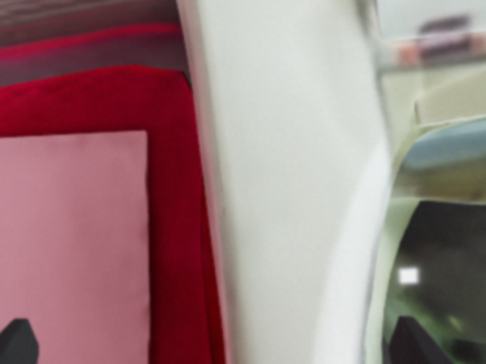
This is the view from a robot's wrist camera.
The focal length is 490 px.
If I wanted my jaws lined up with the surface at (320, 167), how far would I slide sideways? Tell me briefly.
Probably 45 mm right.
If I wanted my jaws lined up with the surface at (266, 345), how far would I slide sideways? Tell me briefly.
Probably 20 mm right.
If I wanted my jaws lined up with the surface at (230, 253), how far would I slide sideways? Tell me briefly.
Probably 5 mm right.
